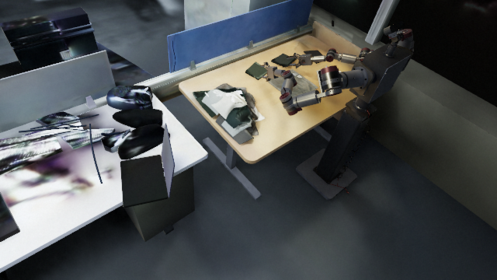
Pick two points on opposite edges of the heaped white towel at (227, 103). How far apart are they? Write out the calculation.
True size: about 19.3 cm
Edge pixels: (217, 111), (240, 95)
Apparent size = sqrt((240 - 217)^2 + (111 - 95)^2) = 28 px
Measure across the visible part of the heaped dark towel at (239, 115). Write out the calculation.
True size: about 17.3 cm
Edge pixels: (226, 121), (249, 112)
Apparent size = sqrt((249 - 226)^2 + (121 - 112)^2) = 25 px
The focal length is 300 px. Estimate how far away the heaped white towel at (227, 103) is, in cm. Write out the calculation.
Distance from the camera = focal length * true size / apparent size = 300 * 19.3 / 28 = 206.8 cm
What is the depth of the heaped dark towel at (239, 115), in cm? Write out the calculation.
Distance from the camera = focal length * true size / apparent size = 300 * 17.3 / 25 = 207.6 cm
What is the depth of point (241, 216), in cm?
242.0
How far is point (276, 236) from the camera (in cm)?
234.0
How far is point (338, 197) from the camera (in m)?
2.645
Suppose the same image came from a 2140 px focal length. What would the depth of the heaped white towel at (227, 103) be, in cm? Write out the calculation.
Distance from the camera = focal length * true size / apparent size = 2140 * 19.3 / 28 = 1475.1 cm
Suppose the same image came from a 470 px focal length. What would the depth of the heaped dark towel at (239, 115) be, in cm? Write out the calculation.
Distance from the camera = focal length * true size / apparent size = 470 * 17.3 / 25 = 325.2 cm
